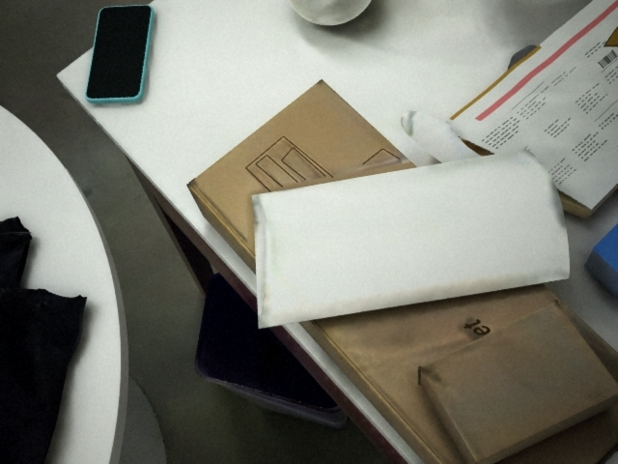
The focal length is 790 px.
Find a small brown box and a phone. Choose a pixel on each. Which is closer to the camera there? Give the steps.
Small brown box: at (507, 393), depth ≈ 63.1 cm
Phone: at (107, 77), depth ≈ 95.7 cm
Comparison: 63.1 < 95.7
Answer: small brown box
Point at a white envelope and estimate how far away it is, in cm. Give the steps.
Position in the image: (315, 274)
Edge pixels: (255, 262), (562, 211)
Apparent size = √((562 − 255)² + (262 − 211)²) = 311 px
Real size ≈ 28.9 cm
Depth = focal length × real size ÷ apparent size = 790 × 28.9 ÷ 311 = 73.4 cm
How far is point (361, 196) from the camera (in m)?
0.760
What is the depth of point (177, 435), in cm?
152.6
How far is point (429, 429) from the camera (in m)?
0.677
